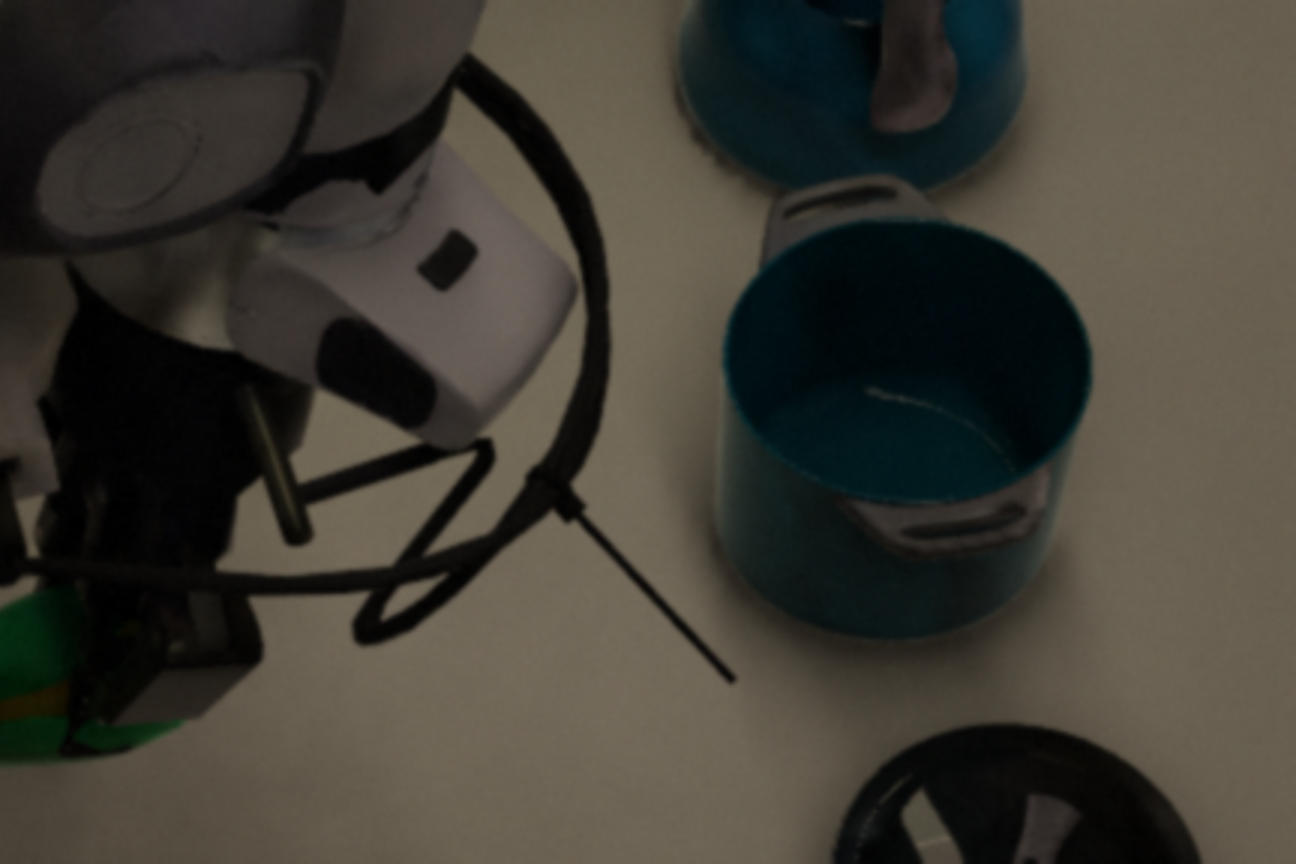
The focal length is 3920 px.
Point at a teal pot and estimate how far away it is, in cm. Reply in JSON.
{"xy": [871, 328], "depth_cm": 128.1}
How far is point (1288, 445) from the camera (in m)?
1.294
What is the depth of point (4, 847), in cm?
119.7
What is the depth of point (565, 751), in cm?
122.1
